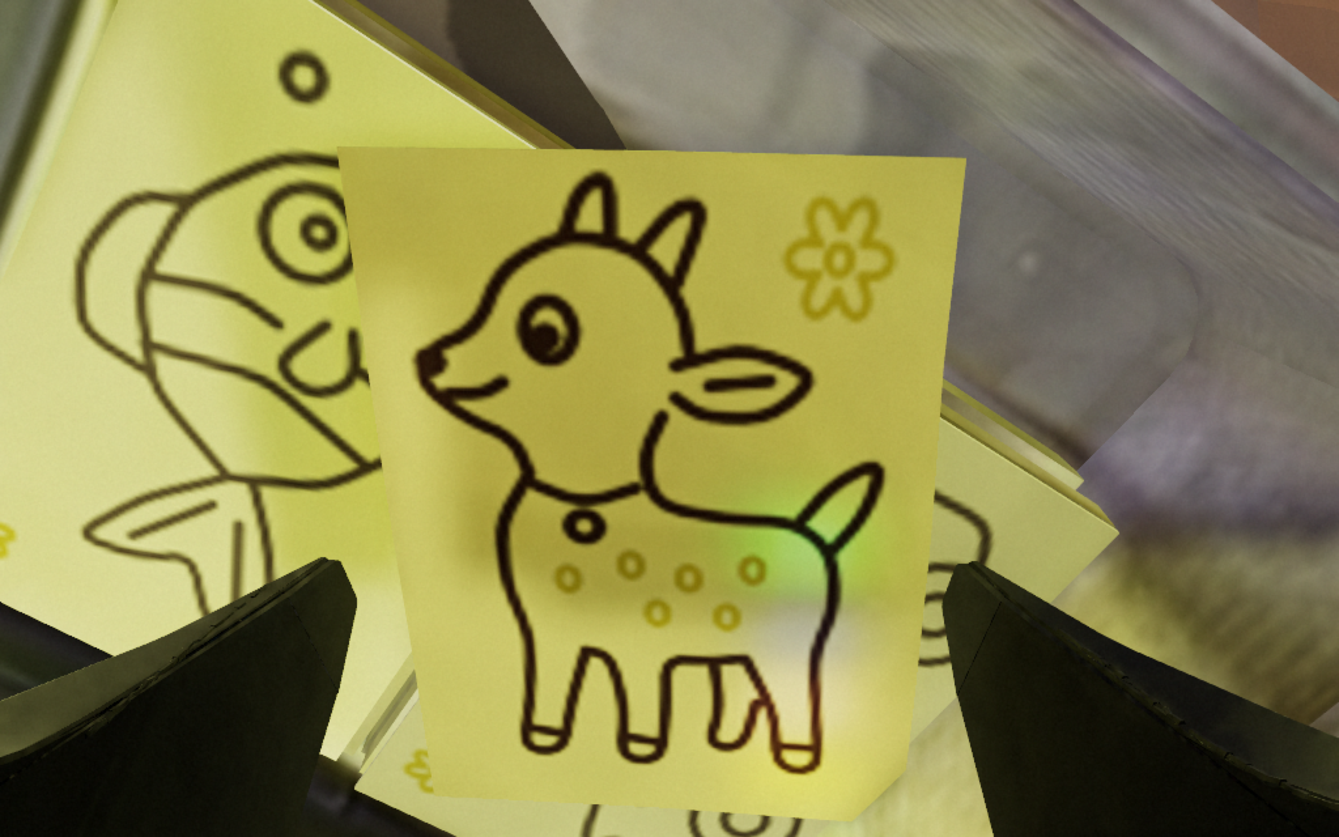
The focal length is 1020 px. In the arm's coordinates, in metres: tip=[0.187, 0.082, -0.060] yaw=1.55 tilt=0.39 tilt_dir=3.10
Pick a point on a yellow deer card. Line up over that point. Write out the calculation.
Yellow deer card: pixel (662, 506)
Where the gripper would land: (647, 497)
Error right in the image ≈ 0.002 m
Error up in the image ≈ -0.002 m
Image right, in the arm's axes = (cos(yaw), sin(yaw)) = (cos(1.55), sin(1.55)) = (0.021, 1.000)
Image up, in the arm's axes = (-sin(yaw), cos(yaw)) = (-1.000, 0.021)
Move = error right × image right + error up × image up = 0.002 × (0.021, 1.000) + (-0.002) × (-1.000, 0.021) = (0.002, 0.002) m
New position = tip + move = (0.187, 0.082) + (0.002, 0.002) = (0.189, 0.084) m
Distance to move = √(0.002² + 0.002²) = 0.003 m
Already lined up (within 0.02 m)? 0.003 < 0.02, so yes
